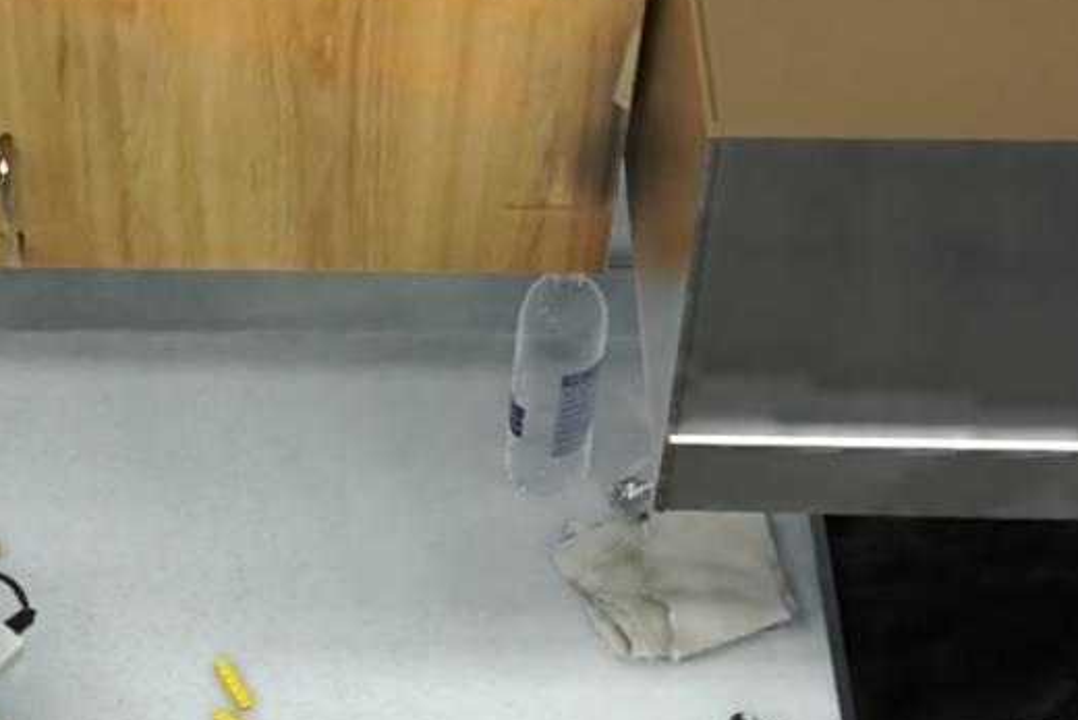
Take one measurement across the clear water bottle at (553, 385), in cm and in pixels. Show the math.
Physical size ≈ 7.2 cm
Opposite edges: (512, 381), (596, 391)
Apparent size = √((596 - 512)² + (391 - 381)²) = 85 px
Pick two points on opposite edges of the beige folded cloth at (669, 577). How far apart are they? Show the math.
Physical size ≈ 17.6 cm
Opposite edges: (580, 603), (774, 548)
Apparent size = √((774 - 580)² + (603 - 548)²) = 202 px
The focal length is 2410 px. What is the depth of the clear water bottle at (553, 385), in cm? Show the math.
Distance from the camera = focal length × physical size / apparent size = 2410 × 7.2 / 85 = 204.1 cm
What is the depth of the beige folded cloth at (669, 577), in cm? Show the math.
Distance from the camera = focal length × physical size / apparent size = 2410 × 17.6 / 202 = 210.0 cm
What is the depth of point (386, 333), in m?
2.286
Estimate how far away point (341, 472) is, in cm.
218.4
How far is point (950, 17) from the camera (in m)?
1.334
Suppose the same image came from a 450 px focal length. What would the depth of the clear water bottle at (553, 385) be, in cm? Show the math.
Distance from the camera = focal length × physical size / apparent size = 450 × 7.2 / 85 = 38.1 cm
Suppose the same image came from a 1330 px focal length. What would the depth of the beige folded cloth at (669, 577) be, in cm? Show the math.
Distance from the camera = focal length × physical size / apparent size = 1330 × 17.6 / 202 = 115.9 cm
